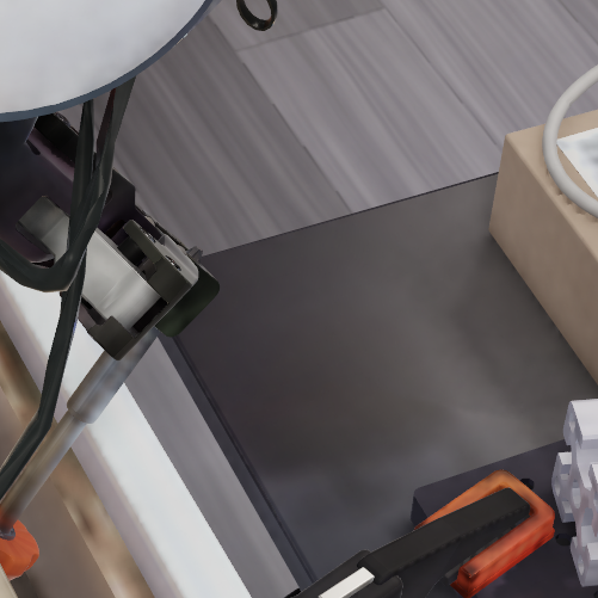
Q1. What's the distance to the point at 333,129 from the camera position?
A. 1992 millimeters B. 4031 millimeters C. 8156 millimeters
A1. A.

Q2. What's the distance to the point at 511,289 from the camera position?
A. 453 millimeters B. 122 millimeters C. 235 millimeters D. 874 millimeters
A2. D.

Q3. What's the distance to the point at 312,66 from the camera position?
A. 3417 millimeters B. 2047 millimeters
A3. B.

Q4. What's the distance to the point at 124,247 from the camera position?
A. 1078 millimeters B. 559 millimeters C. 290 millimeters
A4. B.

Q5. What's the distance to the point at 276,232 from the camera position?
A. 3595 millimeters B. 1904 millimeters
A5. B.

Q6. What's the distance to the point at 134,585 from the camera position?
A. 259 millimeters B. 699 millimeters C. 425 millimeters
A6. B.

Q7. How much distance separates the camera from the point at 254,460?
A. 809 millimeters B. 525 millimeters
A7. A.

